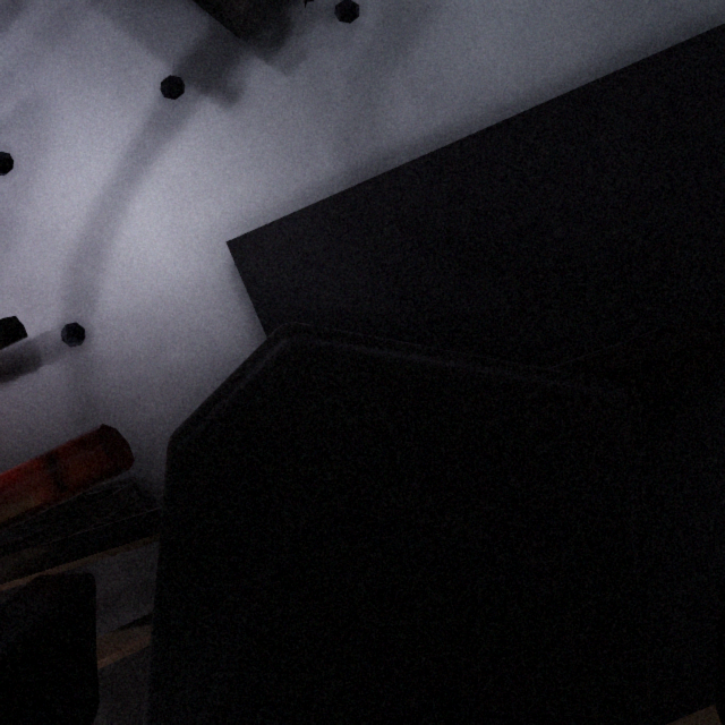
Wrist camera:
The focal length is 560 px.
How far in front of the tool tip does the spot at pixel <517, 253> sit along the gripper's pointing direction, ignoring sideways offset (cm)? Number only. 2.1
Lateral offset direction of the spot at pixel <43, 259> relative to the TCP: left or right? left
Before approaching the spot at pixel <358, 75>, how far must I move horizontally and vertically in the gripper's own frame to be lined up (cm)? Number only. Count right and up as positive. [-0.6, 9.8]
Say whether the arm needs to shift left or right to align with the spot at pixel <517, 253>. right
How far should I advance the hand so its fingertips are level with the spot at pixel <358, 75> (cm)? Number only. 3.2
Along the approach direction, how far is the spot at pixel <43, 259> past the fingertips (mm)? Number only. 32
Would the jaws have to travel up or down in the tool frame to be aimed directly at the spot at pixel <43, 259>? up
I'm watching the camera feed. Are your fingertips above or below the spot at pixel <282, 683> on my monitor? above
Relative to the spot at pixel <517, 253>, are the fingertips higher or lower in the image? lower
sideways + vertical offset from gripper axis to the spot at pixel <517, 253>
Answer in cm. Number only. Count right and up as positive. [2.4, 5.9]
